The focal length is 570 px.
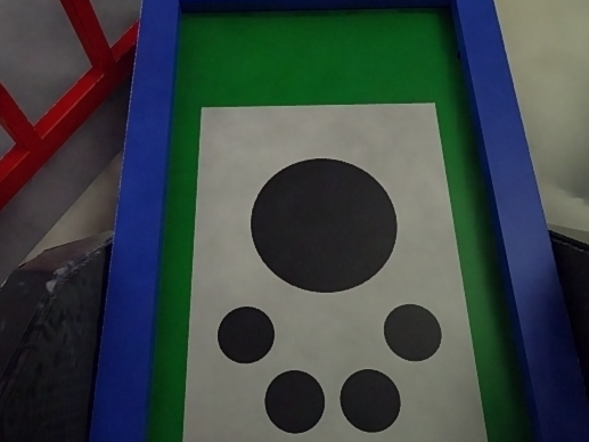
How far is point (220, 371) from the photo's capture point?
0.09m

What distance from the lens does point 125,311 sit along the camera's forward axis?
0.284 feet

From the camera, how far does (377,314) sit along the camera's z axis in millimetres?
91

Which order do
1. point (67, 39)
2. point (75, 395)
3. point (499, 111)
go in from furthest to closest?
point (67, 39), point (499, 111), point (75, 395)

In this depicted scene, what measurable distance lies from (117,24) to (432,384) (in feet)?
0.36

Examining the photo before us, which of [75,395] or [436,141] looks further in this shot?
[436,141]

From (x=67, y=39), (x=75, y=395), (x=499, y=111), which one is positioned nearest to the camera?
(x=75, y=395)

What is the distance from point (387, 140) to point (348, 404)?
47mm

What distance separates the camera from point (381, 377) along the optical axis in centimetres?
8.7

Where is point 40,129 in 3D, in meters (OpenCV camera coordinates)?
(-0.054, -0.019, 0.118)

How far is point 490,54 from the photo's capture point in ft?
0.35

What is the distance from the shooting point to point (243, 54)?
11.2cm

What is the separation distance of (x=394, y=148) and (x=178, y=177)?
3.9cm

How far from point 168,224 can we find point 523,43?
0.10 m

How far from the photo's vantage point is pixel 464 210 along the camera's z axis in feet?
0.32

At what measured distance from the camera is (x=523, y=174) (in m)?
0.10

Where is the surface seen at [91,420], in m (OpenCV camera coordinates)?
(-0.029, 0.028, 0.080)

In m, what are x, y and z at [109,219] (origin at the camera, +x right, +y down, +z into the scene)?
(-0.040, 0.000, 0.121)

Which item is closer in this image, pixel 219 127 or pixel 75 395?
pixel 75 395

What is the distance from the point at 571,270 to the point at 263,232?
4.8 centimetres

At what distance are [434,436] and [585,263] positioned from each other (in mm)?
33

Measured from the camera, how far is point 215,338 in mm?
89

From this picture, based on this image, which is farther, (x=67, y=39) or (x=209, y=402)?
(x=67, y=39)
